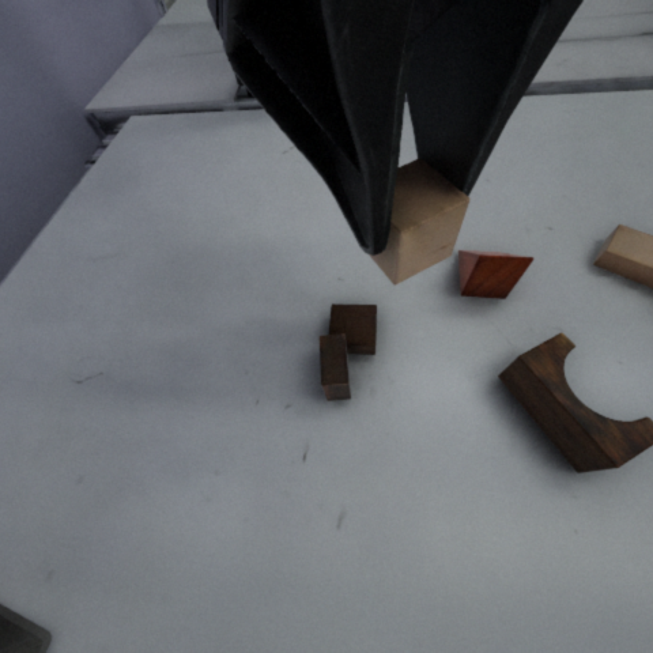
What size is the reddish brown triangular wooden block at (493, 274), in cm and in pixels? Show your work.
Real size ≈ 3.7 cm
Endpoints: (460, 273), (520, 276)
Apparent size = sqrt((520 - 460)^2 + (276 - 273)^2) = 60 px
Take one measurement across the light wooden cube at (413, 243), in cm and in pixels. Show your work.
Real size ≈ 4.3 cm
Endpoints: (401, 282), (437, 172)
Apparent size = sqrt((437 - 401)^2 + (282 - 172)^2) = 116 px
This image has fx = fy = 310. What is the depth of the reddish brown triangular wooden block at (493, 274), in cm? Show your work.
Depth = focal length * real size / apparent size = 310 * 3.7 / 60 = 19.1 cm
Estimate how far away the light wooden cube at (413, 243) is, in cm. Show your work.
Depth = focal length * real size / apparent size = 310 * 4.3 / 116 = 11.5 cm
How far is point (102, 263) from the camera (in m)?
0.26
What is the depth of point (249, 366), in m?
0.20
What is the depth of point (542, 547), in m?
0.15
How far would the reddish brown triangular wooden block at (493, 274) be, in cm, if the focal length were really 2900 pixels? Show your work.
Depth = focal length * real size / apparent size = 2900 * 3.7 / 60 = 178.8 cm
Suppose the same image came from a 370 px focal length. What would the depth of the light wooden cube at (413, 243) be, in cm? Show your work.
Depth = focal length * real size / apparent size = 370 * 4.3 / 116 = 13.7 cm
